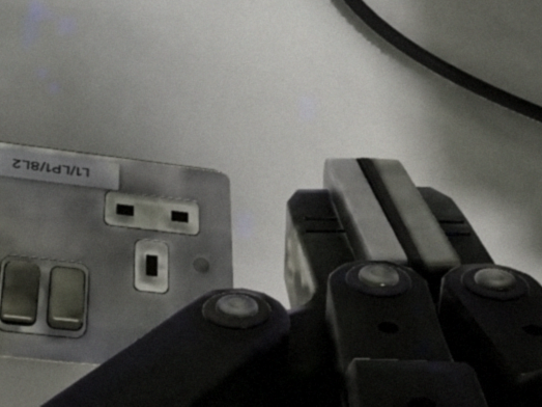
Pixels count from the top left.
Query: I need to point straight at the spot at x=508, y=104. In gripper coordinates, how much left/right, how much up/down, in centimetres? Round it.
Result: right: 13 cm, down: 8 cm
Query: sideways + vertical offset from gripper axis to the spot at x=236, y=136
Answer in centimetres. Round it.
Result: right: 1 cm, down: 9 cm
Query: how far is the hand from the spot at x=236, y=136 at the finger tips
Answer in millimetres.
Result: 257 mm
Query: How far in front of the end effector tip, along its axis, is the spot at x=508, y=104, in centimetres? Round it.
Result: 26 cm
